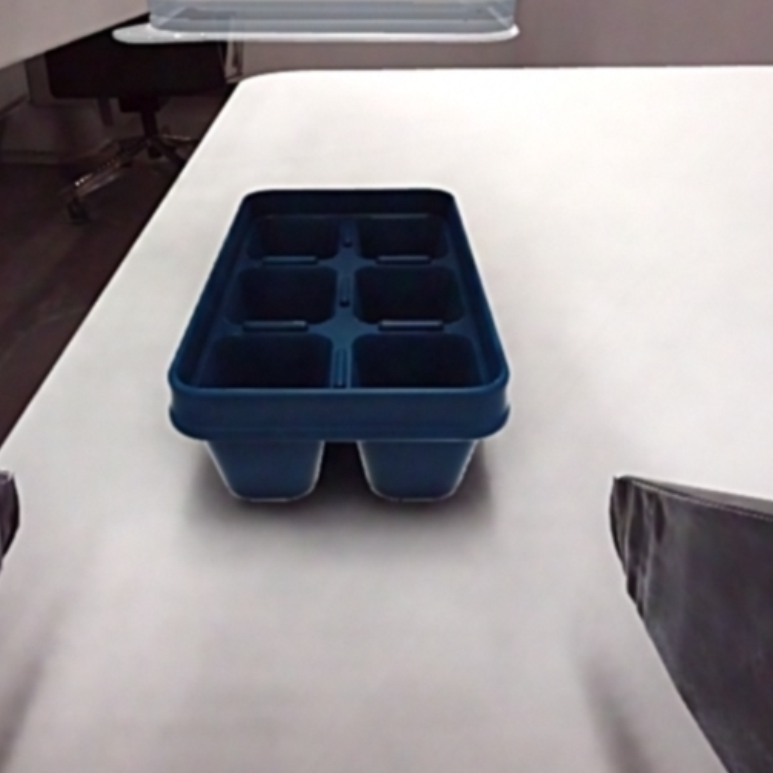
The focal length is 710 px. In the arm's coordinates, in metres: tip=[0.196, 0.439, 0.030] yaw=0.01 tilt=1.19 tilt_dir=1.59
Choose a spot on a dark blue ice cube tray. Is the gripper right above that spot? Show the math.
Dark blue ice cube tray: at (378, 269)
Going straight down, the gripper lands at: (319, 637)
Offset right in the image ≈ 0.012 m
Offset up in the image ≈ 0.097 m
Image right, in the arm's axes = (cos(yaw), sin(yaw)) = (cos(0.01), sin(0.01)) = (1.000, 0.010)
Image up, in the arm's axes = (-sin(yaw), cos(yaw)) = (-0.010, 1.000)
Move = offset right × image right + offset up × image up = 0.012 × (1.000, 0.010) + 0.097 × (-0.010, 1.000) = (0.011, 0.097) m
New position = tip + move = (0.196, 0.439) + (0.011, 0.097) = (0.207, 0.536) m
Distance to move = √(0.011² + 0.097²) = 0.098 m
Lined up (within 0.02 m)? 0.098 ≥ 0.02, so no
